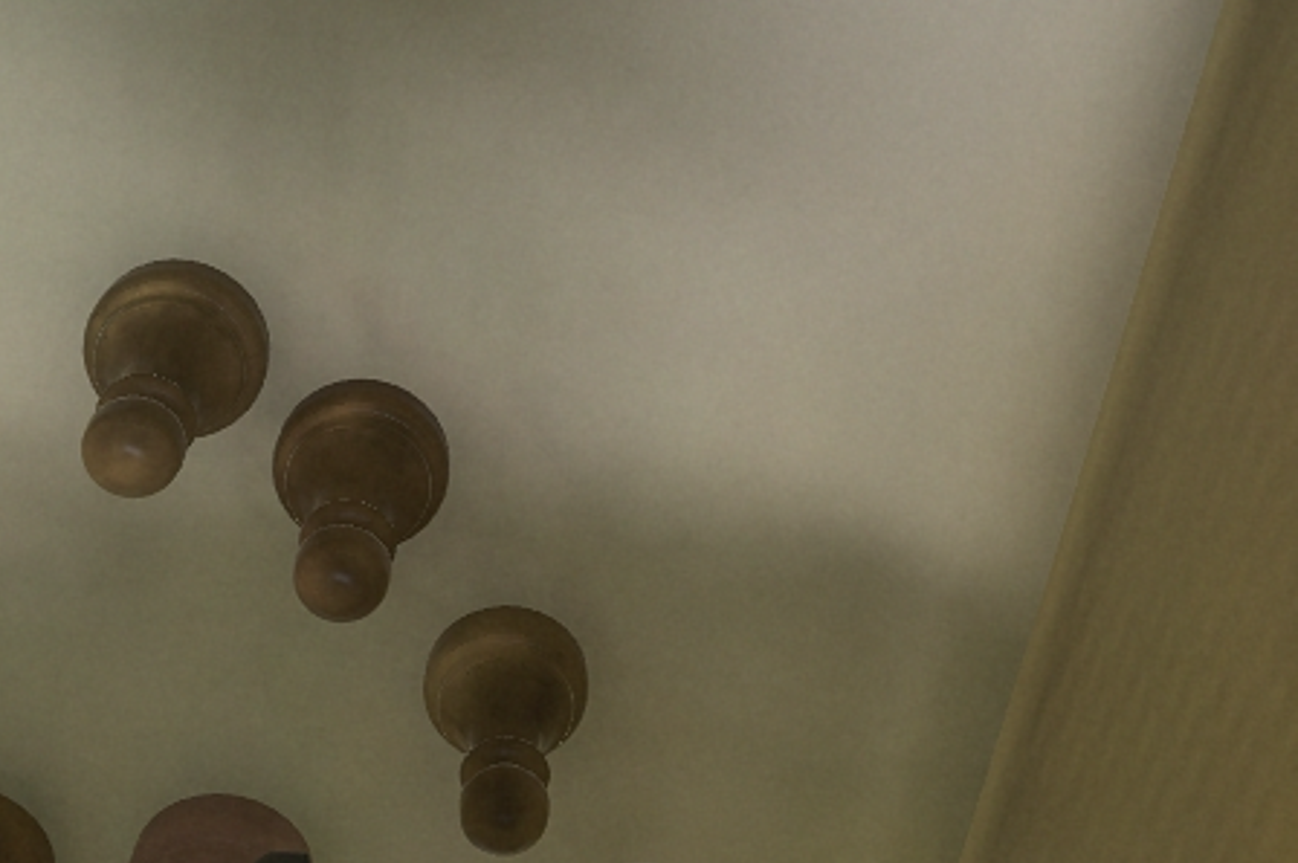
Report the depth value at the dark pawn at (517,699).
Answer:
About 130 millimeters
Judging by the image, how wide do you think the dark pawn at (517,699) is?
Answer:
About 11 millimeters
